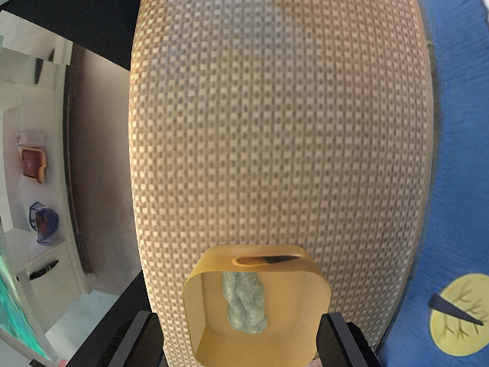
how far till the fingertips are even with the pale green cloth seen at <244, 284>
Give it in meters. 0.196
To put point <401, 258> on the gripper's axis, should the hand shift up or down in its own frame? down
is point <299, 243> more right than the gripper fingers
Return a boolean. True
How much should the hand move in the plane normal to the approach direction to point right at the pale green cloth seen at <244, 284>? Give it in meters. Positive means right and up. 0.002, -0.115
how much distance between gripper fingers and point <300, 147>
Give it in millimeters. 254
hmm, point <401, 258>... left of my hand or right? right
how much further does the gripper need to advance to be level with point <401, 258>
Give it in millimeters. 220
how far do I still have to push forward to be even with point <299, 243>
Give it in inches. 9.2
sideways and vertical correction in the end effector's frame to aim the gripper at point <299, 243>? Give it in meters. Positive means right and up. 0.083, -0.071
